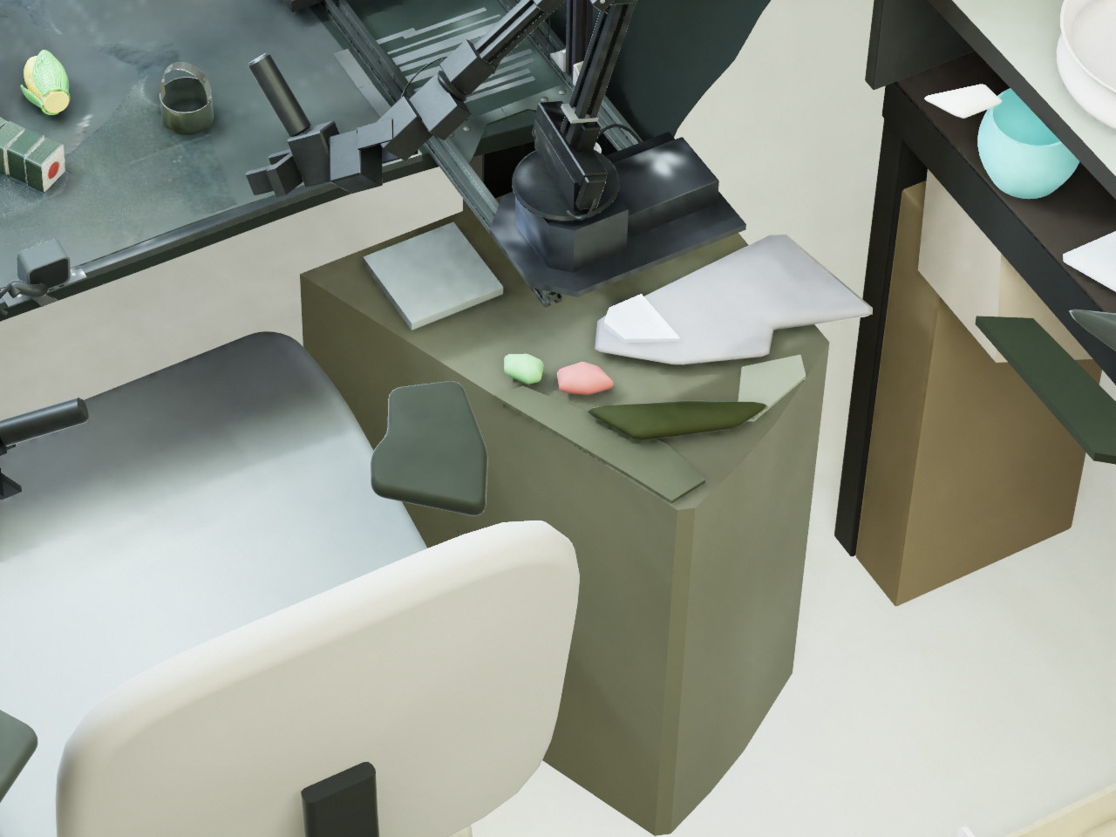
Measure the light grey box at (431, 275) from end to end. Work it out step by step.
Physical size ≈ 11.2 cm
Endpoints: (385, 294), (480, 256)
Size in the image = √((480 − 385)² + (294 − 256)²) = 102 px
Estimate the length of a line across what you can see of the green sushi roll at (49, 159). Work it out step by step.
Physical size ≈ 5.2 cm
Endpoints: (27, 182), (63, 146)
Size in the image = √((63 − 27)² + (182 − 146)²) = 51 px
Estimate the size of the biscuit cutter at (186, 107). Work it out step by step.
Physical size ≈ 7.8 cm
Endpoints: (183, 62), (188, 135)
Size in the image = √((188 − 183)² + (135 − 62)²) = 73 px
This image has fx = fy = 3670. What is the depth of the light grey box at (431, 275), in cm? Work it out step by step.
Distance = focal length × physical size / size in the image = 3670 × 11.2 / 102 = 403.0 cm
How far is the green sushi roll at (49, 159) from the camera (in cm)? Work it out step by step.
Distance = focal length × physical size / size in the image = 3670 × 5.2 / 51 = 374.2 cm
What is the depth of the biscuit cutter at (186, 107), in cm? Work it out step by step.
Distance = focal length × physical size / size in the image = 3670 × 7.8 / 73 = 392.1 cm
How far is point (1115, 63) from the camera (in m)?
3.537
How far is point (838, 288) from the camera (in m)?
3.872
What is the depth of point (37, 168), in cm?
367.0
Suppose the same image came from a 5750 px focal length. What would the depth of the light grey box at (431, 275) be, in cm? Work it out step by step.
Distance = focal length × physical size / size in the image = 5750 × 11.2 / 102 = 631.4 cm
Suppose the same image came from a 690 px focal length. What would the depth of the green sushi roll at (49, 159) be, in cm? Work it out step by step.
Distance = focal length × physical size / size in the image = 690 × 5.2 / 51 = 70.4 cm
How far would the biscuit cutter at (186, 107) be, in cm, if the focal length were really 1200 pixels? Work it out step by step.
Distance = focal length × physical size / size in the image = 1200 × 7.8 / 73 = 128.2 cm
